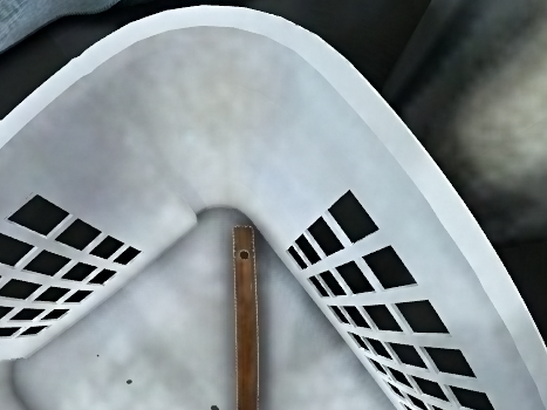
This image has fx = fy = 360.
- more remote of the white basket at (x=269, y=115) and the wooden spoon at (x=250, y=377): the wooden spoon
- depth of the point at (x=53, y=166): 67 mm
- camera-to-point at (x=362, y=177) distance: 66 mm
- nearer the camera, the point at (x=464, y=83) or the point at (x=466, y=227): the point at (x=466, y=227)
- the point at (x=477, y=141) distance from viewpoint: 109 mm
- the point at (x=539, y=258) range from camera: 177 mm
- depth reading for the point at (x=350, y=175): 69 mm
- distance between the white basket at (x=269, y=115) and the wooden spoon at (x=250, y=377): 112 mm
